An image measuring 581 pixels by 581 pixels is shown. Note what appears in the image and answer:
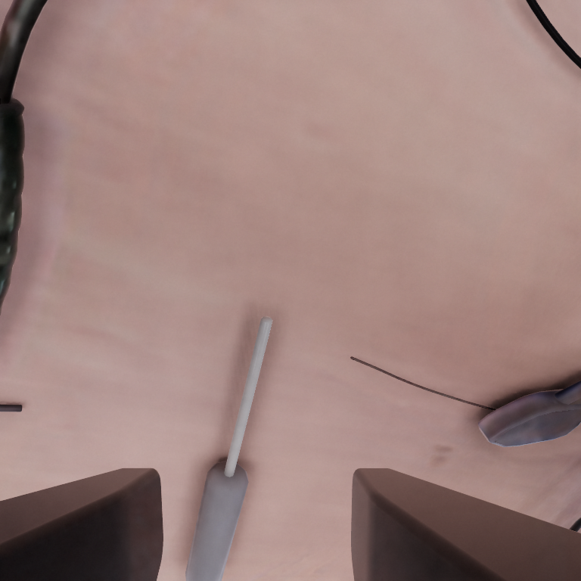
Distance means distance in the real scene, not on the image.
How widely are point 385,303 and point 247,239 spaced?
5.9cm

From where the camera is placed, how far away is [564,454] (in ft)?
0.99

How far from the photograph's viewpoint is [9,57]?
14.3cm

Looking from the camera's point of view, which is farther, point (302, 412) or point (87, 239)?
point (302, 412)

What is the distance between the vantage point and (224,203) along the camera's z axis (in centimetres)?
18.8

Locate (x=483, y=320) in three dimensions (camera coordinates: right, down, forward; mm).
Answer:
(75, 12, 239)

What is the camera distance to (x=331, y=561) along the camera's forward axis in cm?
31.3

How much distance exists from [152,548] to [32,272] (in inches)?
5.70

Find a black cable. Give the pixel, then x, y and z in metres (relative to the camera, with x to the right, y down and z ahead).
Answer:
[563,46], at (0.078, -0.069, 0.174)

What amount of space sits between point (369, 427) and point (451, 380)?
0.04 m

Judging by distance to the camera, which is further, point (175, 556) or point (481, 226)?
point (175, 556)

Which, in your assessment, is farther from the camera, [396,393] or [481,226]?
[396,393]

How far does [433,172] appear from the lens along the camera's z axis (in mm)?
197

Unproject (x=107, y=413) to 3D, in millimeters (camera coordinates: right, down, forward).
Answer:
(-67, 45, 226)

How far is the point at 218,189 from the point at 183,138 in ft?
0.06

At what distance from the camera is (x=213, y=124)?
0.570 feet

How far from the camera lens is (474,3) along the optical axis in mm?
170

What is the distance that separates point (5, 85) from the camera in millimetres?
147
